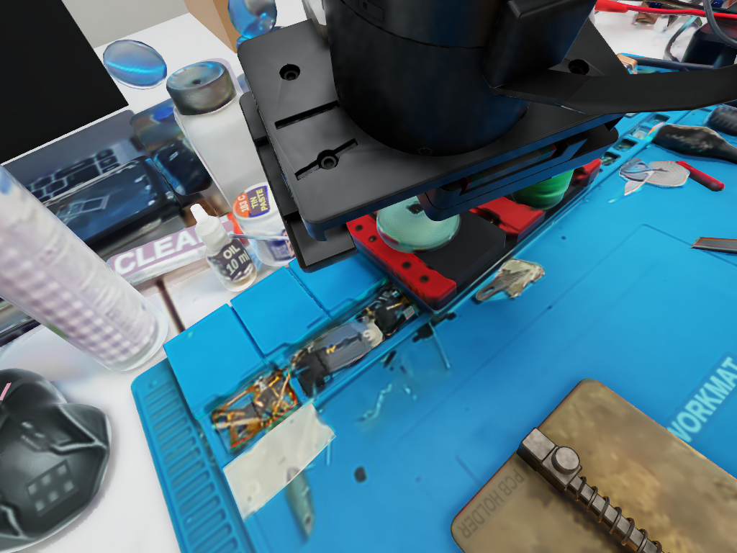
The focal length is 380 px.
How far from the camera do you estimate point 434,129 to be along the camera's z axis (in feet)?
0.29

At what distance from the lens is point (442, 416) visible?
0.537 feet

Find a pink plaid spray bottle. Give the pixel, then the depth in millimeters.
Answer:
(49, 252), 160 millimeters

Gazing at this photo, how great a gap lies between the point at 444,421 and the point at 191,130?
0.22 meters

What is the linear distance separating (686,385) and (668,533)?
0.06 metres

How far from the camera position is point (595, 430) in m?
0.15

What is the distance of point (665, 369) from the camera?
159 mm

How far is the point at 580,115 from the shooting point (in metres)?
0.10

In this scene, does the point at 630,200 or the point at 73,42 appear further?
the point at 73,42

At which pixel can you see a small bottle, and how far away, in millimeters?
[233, 260], 218 millimeters

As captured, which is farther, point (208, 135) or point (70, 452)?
point (208, 135)

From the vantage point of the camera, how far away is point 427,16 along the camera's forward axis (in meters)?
0.06

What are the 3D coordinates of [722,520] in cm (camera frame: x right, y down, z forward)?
(11.4, 7.9, 12.3)

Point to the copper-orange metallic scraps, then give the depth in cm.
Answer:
[263,392], 18.0 cm

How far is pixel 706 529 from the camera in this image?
0.12 metres

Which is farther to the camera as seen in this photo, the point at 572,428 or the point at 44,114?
the point at 44,114

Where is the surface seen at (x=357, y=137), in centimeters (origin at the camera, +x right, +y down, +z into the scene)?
(-0.3, -3.8, 10.3)

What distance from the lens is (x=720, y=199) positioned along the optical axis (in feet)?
0.68

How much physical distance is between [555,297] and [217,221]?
0.18m

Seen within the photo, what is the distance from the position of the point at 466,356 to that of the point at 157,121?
0.35 m
